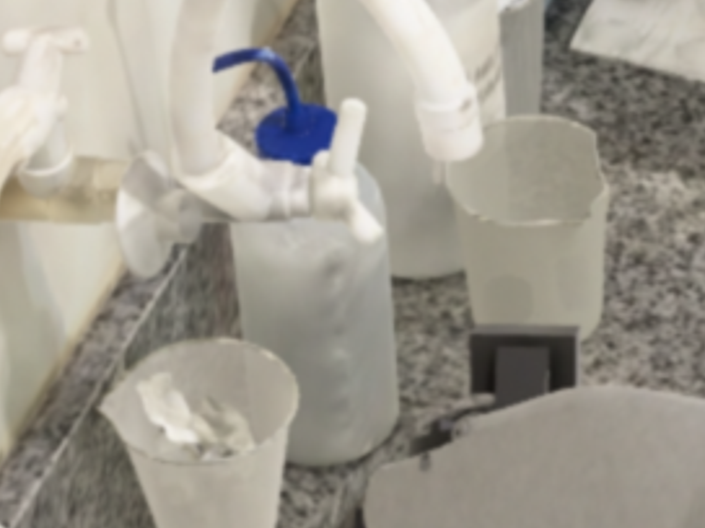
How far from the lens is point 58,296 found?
5.445 feet

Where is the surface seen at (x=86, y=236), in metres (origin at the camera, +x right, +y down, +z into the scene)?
(-0.119, -0.012, 1.678)

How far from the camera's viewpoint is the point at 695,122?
6.334 ft

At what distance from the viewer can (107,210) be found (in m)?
1.559

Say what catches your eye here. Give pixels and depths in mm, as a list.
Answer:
- white tap spout (441,78): 1314 mm
- white wall tap (6,148): 1488 mm
- white plastic tap handle (338,187): 1544 mm

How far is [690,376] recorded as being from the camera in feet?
5.850

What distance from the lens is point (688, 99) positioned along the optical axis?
6.384 feet

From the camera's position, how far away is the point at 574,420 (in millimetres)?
1242

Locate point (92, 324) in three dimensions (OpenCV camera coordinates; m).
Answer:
(-0.117, 0.027, 1.696)

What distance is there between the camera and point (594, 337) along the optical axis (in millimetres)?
1810

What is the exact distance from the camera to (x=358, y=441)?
1.746m
